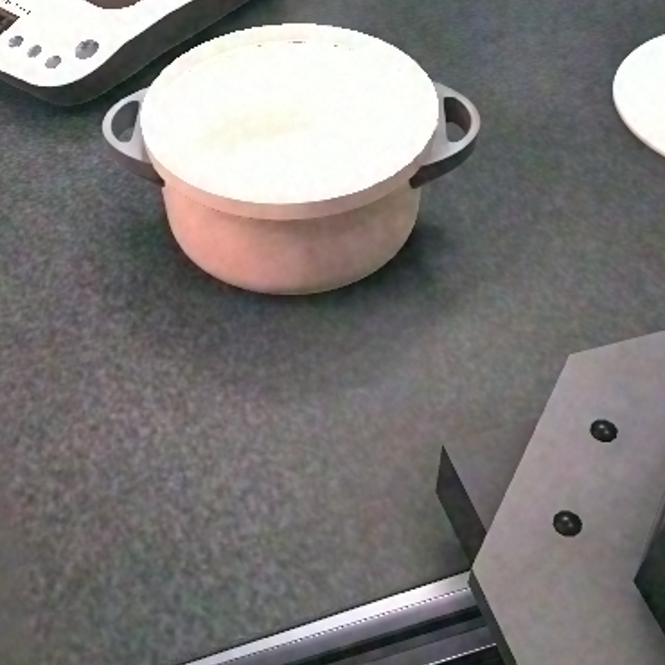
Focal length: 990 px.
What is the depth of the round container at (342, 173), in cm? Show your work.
Real size ≈ 12.4 cm
Opposite edges: (176, 240), (412, 59)
Size in the image = √((412 - 176)² + (240 - 59)²) = 297 px
Distance from the camera = focal length · real size / size in the image = 990 · 12.4 / 297 = 41.3 cm
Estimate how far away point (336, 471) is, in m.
0.35
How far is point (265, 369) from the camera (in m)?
0.38
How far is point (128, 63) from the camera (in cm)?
48.3
